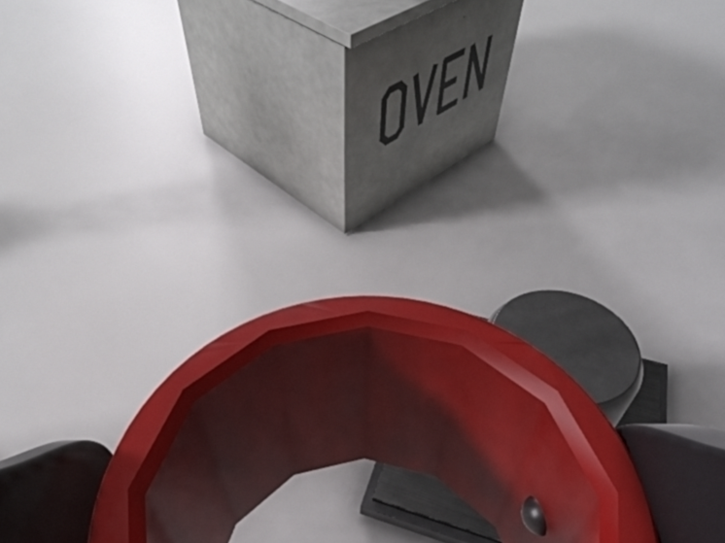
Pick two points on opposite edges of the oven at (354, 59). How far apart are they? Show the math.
True span ≈ 16.2 cm
Opposite edges: (198, 106), (521, 9)
Apparent span = sqrt((521 - 198)^2 + (106 - 9)^2) = 337 px
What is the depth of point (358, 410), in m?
0.101
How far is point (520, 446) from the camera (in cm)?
8.6
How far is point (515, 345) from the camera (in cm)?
8.1
